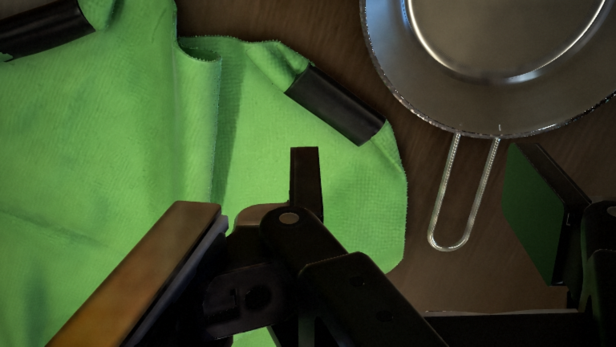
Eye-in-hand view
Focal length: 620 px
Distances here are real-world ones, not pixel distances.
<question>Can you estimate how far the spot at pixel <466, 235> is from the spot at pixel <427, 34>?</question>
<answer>10.6 cm</answer>
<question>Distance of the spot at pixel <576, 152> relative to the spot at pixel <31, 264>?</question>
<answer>30.2 cm</answer>
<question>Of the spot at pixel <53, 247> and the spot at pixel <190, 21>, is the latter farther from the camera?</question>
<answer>nope</answer>
